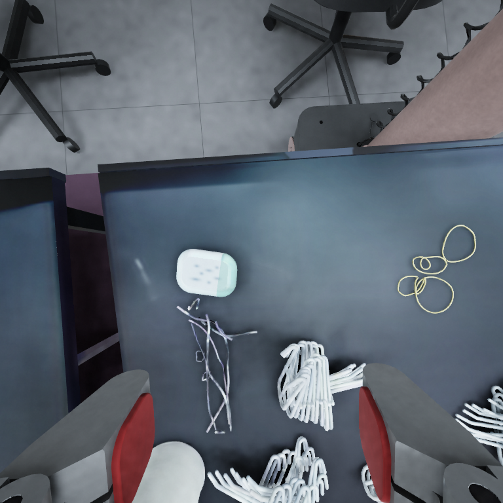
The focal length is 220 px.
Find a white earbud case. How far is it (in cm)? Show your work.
Position in the image: (199, 272)
Edge pixels: (176, 268), (236, 276)
Apparent span = √((236 - 176)² + (276 - 268)²) = 61 px
True span ≈ 6.0 cm
Depth = focal length × true span / apparent span = 220 × 6.0 / 61 = 21.6 cm
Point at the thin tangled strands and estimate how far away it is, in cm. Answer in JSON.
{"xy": [225, 397], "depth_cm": 21.1}
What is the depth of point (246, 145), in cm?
99.0
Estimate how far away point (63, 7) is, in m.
0.97
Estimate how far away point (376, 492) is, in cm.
8.2
